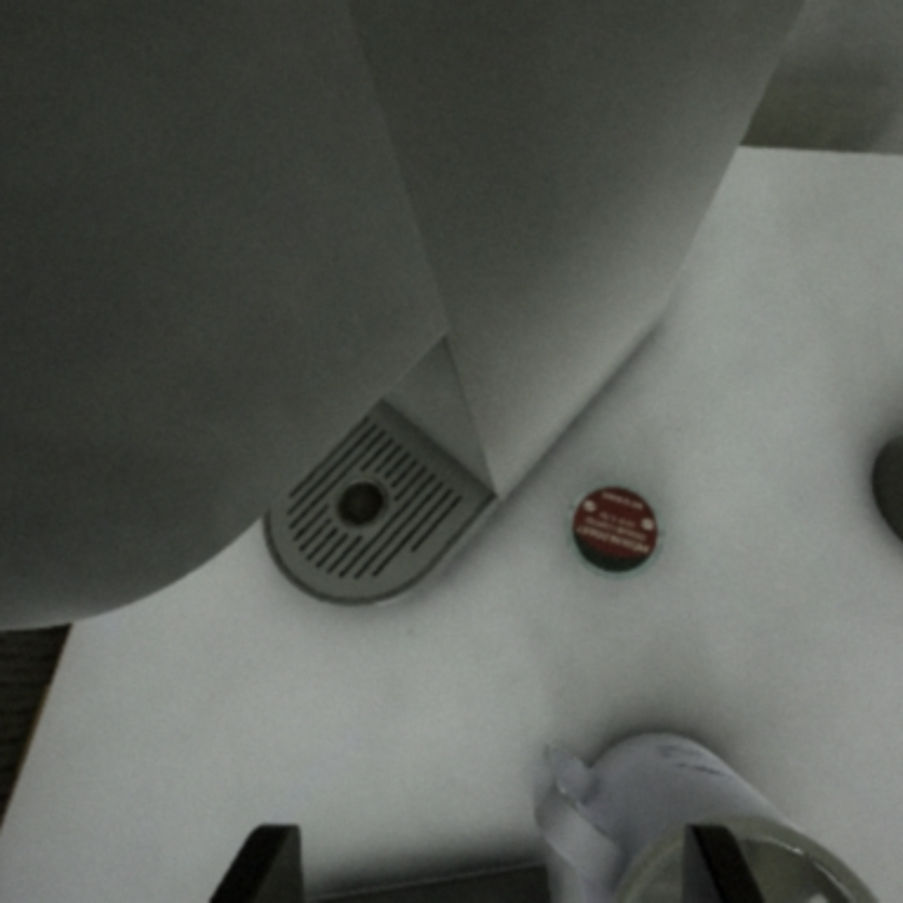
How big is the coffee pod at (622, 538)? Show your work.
Actual size ≈ 4.8 cm
Edges: (578, 494), (651, 566)
Apparent size = √((651 − 578)² + (566 − 494)²) = 103 px
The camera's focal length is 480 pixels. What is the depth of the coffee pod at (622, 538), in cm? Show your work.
Depth = focal length × actual size / apparent size = 480 × 4.8 / 103 = 22.4 cm
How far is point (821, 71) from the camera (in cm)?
47.8
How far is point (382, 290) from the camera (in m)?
0.073
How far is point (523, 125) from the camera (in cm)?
7.4
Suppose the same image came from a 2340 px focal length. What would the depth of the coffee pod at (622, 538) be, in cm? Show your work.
Depth = focal length × actual size / apparent size = 2340 × 4.8 / 103 = 109.0 cm
